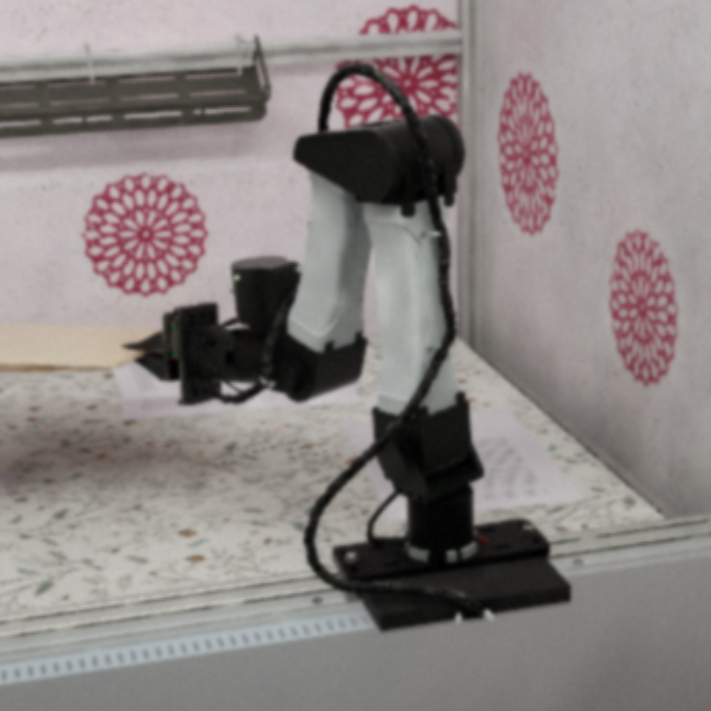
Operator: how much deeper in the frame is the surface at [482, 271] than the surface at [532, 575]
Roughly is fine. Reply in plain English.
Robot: 0.8 meters, approximately.
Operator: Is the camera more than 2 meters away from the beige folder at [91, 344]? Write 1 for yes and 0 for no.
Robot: 0
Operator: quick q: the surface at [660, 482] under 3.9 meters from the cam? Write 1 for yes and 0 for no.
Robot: 1
